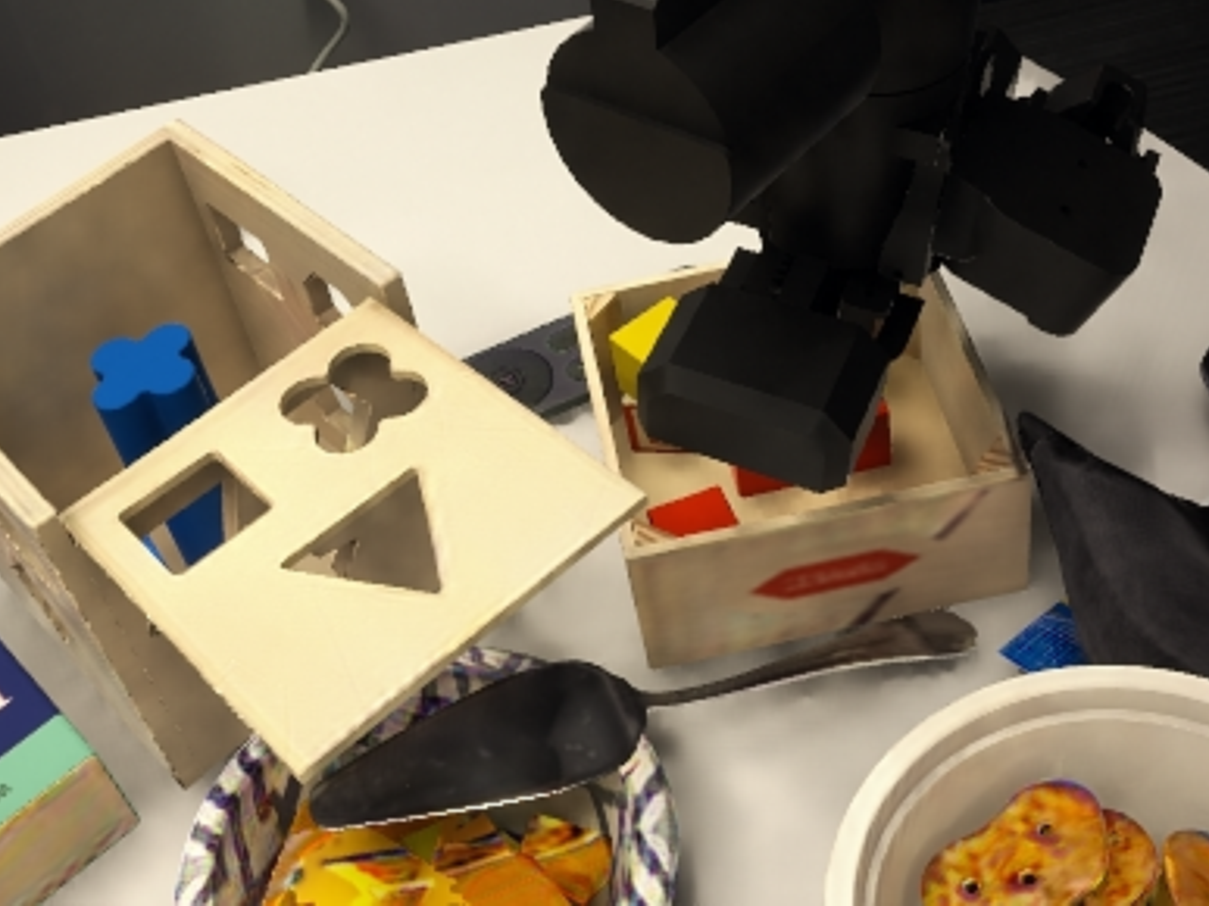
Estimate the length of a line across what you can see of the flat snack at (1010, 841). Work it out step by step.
True span ~ 4.1 cm
Edges: (953, 841), (1105, 841)
Apparent span = 1105 - 953 = 152 px
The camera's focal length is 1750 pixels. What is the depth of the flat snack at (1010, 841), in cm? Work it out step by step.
Depth = focal length * true span / apparent span = 1750 * 4.1 / 152 = 47.2 cm
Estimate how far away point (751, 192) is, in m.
0.404
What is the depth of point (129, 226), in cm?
64.2
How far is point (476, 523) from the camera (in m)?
0.487
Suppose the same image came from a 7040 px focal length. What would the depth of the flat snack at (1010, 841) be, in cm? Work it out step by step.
Depth = focal length * true span / apparent span = 7040 * 4.1 / 152 = 189.9 cm
